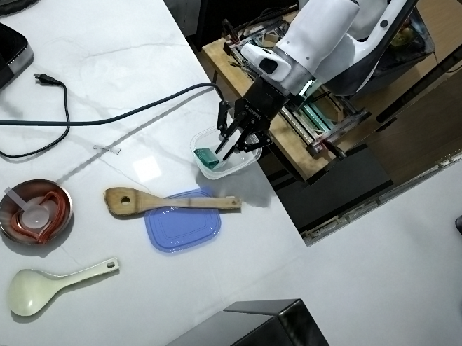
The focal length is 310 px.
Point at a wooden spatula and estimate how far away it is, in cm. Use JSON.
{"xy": [141, 202], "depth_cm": 66.3}
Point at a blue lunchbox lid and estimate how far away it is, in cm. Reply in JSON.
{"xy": [197, 225], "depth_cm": 67.4}
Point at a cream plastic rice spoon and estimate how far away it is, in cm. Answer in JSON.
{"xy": [32, 290], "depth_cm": 57.7}
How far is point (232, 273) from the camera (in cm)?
65.8
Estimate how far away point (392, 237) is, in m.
0.76
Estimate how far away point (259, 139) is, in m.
1.88
